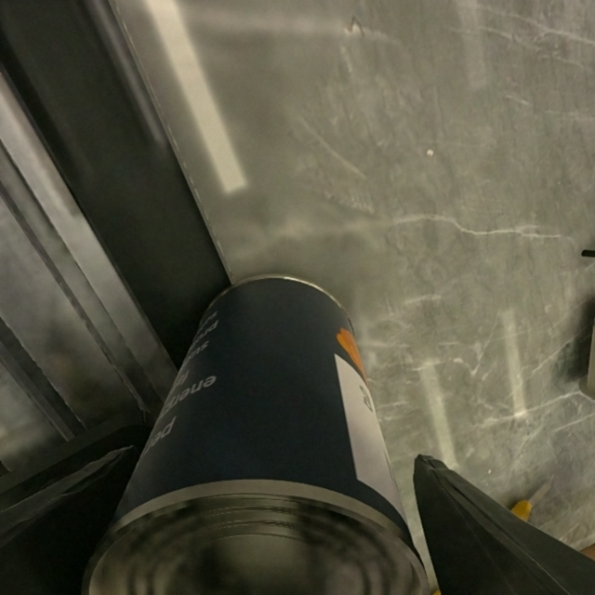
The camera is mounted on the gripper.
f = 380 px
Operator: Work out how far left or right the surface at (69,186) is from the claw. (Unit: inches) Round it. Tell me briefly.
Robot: Best guess: 3 inches left.
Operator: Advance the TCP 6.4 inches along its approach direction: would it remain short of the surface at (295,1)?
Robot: no
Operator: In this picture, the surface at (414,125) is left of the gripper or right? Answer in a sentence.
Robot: The answer is right.
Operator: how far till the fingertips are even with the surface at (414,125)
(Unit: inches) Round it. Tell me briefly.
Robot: Estimated 5 inches.
